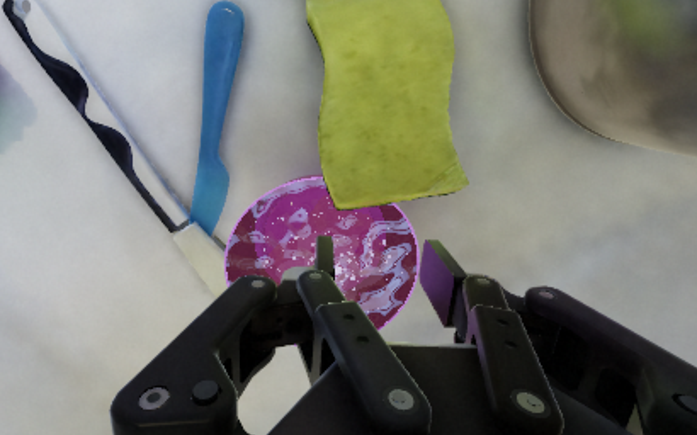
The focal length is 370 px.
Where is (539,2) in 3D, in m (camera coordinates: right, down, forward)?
(0.108, -0.123, 0.214)

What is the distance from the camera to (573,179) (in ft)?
0.912

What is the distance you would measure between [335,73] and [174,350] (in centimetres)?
15.4

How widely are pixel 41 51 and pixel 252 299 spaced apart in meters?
0.215

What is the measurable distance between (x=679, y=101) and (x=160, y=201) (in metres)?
0.284

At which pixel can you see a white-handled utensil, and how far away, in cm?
(72, 84), 20.8 cm

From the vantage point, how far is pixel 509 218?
0.936 ft

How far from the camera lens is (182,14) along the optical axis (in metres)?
0.208

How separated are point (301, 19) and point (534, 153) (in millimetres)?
182

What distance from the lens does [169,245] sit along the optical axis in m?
0.266

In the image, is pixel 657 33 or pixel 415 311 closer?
pixel 657 33

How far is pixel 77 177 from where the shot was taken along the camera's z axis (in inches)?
9.41

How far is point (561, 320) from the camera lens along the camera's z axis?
118 mm

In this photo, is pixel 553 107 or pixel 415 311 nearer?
pixel 553 107

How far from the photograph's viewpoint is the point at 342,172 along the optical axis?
0.187 m

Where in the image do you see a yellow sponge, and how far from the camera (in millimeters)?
(388,97), 192 millimeters

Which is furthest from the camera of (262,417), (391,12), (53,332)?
(262,417)

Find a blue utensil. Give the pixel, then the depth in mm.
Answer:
[230, 17], 205 mm

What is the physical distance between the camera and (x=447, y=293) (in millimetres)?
143

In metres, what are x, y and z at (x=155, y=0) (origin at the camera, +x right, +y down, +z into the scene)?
(-0.113, -0.127, 0.204)
